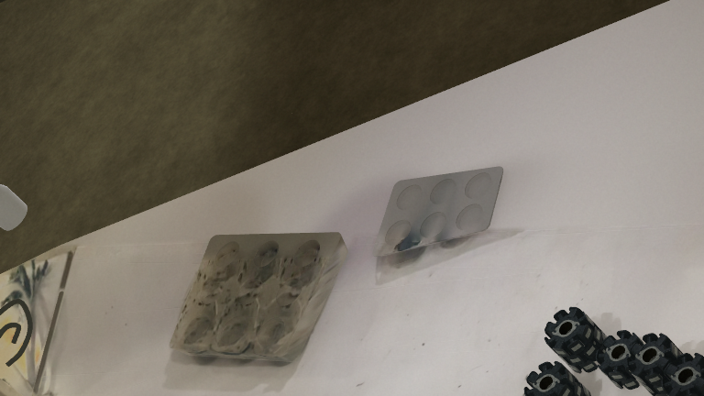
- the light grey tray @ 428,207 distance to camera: 3.3 m
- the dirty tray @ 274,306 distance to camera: 3.4 m
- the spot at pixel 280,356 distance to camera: 3.3 m
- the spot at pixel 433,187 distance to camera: 3.3 m
